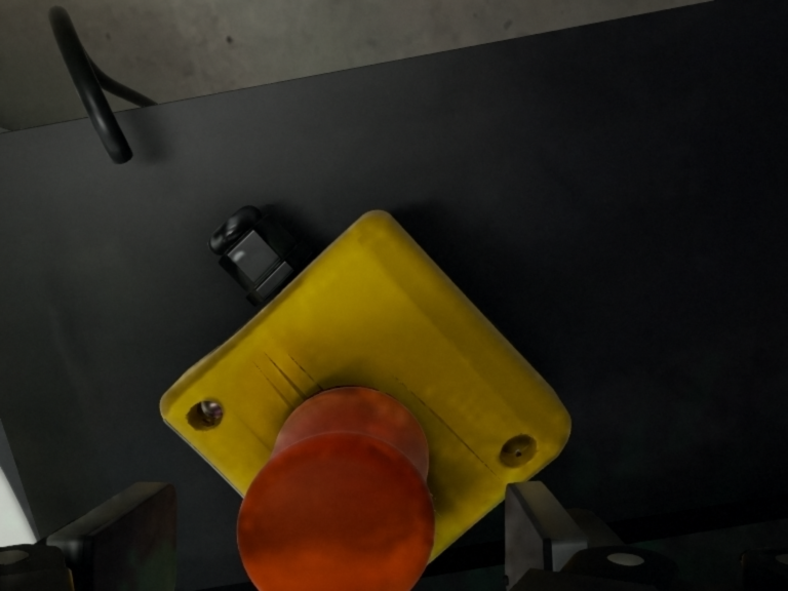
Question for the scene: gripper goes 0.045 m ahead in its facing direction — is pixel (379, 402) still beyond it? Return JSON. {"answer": false}
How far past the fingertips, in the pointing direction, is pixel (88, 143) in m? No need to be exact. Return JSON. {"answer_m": 0.08}
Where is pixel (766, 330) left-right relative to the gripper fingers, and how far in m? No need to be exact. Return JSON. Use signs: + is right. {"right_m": 0.13}
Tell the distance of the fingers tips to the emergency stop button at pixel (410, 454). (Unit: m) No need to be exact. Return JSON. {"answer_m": 0.02}
